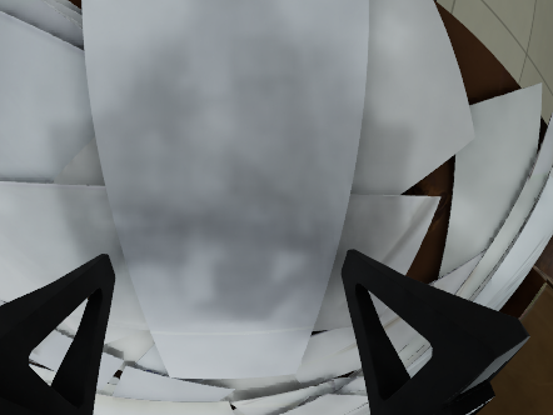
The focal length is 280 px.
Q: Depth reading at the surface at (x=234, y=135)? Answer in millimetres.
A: approx. 91 mm
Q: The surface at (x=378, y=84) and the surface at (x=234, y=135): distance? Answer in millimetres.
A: approx. 58 mm
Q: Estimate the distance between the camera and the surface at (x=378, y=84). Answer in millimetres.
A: approx. 94 mm
